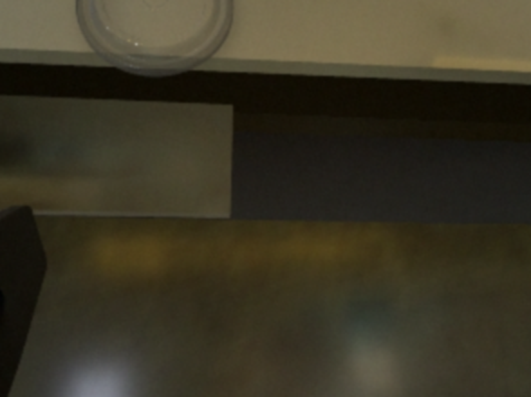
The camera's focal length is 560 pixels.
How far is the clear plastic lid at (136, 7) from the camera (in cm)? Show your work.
Actual size ≈ 9.2 cm
Opposite edges: (76, 7), (232, 7)
Size in the image = 232 − 76 = 156 px
Depth = focal length × actual size ÷ size in the image = 560 × 9.2 ÷ 156 = 33.0 cm
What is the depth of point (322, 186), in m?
0.872
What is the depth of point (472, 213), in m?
1.075
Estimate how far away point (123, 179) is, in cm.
42.9
